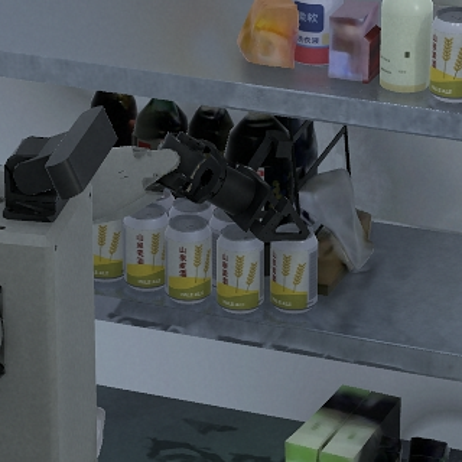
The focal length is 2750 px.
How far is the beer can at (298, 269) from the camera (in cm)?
383.9
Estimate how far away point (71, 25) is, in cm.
392.3
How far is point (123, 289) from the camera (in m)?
3.951
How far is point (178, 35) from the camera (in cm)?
388.2
